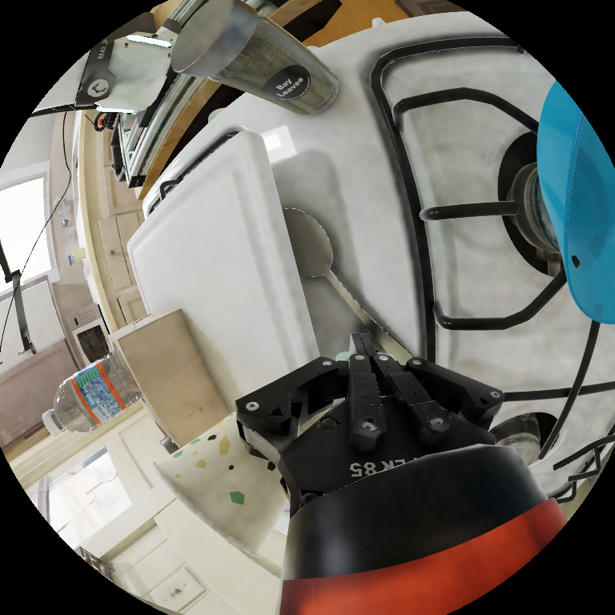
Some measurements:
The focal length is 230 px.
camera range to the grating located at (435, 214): 0.090 meters
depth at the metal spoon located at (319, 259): 0.158 meters
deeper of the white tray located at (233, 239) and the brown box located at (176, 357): The brown box
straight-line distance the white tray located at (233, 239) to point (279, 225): 0.036 meters
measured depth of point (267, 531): 0.087 meters
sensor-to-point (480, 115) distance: 0.083 meters
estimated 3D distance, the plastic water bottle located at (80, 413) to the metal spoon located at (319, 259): 0.264 meters
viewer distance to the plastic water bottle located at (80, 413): 0.128 meters
